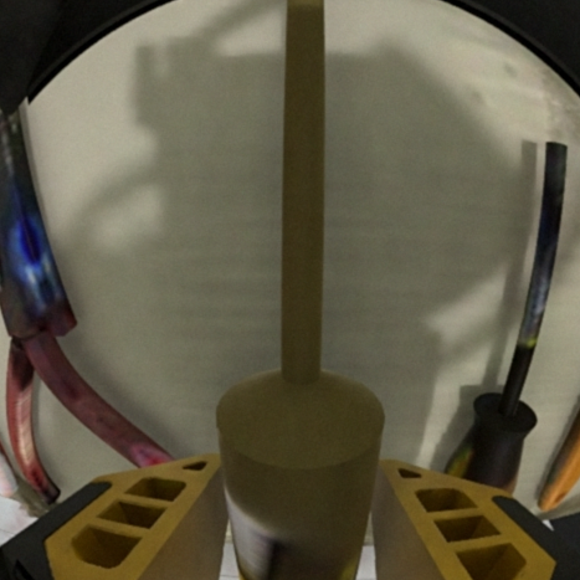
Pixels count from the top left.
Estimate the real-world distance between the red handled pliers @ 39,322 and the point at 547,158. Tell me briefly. approx 148 mm
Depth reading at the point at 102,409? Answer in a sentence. Its depth is about 100 mm.
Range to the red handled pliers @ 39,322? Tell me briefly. Estimated at 93 mm.
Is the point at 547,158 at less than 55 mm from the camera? No
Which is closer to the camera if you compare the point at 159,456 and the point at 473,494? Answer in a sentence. The point at 473,494 is in front.
